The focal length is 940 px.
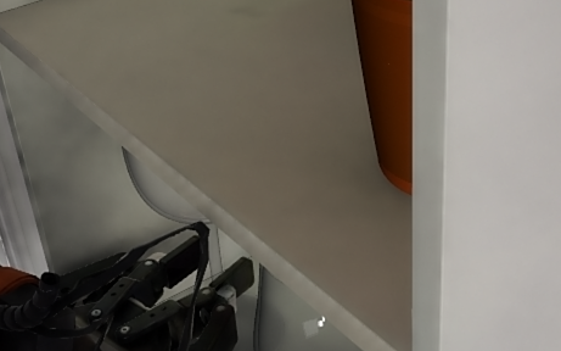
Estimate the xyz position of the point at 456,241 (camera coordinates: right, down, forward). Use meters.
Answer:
(0.046, 0.017, 0.245)

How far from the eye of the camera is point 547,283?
0.927 feet

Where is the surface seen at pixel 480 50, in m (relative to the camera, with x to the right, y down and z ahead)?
(0.047, -0.029, 0.218)

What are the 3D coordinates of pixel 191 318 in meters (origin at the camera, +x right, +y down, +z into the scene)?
(-0.031, 0.051, 0.333)

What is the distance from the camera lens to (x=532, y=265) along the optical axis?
10.75 inches

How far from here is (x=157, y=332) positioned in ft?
1.854

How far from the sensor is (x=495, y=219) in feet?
0.826

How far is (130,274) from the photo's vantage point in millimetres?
608

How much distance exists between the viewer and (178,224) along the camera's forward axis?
0.669 m

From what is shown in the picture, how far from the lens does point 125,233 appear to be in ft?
2.114

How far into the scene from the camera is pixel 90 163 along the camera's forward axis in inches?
23.77

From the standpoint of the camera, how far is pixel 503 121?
235 millimetres
